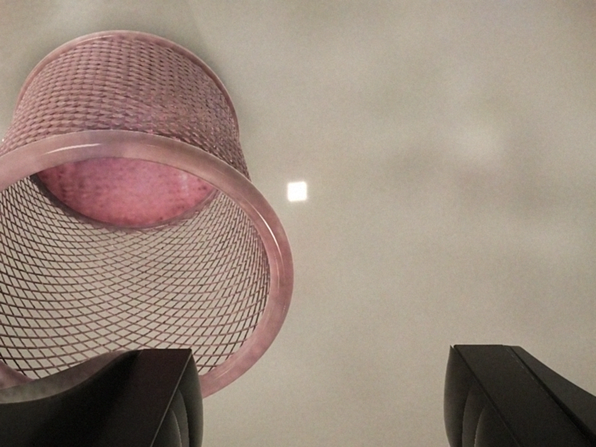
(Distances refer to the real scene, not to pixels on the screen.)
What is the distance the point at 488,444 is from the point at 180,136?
10.3 centimetres

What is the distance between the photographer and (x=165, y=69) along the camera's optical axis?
0.651 feet

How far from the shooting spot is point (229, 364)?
0.592ft

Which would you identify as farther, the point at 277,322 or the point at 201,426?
the point at 277,322

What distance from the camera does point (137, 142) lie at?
0.14 meters

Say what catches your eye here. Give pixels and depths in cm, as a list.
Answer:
- pink pen holder (168, 113): 17.0 cm

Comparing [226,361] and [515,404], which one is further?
[226,361]

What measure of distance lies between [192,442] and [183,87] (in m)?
0.12

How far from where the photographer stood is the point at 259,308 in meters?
0.18

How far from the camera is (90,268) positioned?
0.746 ft

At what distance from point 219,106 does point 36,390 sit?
144mm

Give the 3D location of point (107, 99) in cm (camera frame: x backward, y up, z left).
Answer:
(-16.8, 3.2, 4.9)

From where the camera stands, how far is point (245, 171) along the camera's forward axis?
184 millimetres

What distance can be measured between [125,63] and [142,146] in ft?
0.22

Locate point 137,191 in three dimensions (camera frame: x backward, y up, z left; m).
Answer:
(-0.249, 0.012, 0.062)

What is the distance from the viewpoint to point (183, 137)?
0.16 meters

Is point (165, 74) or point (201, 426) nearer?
point (201, 426)

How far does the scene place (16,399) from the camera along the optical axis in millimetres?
69
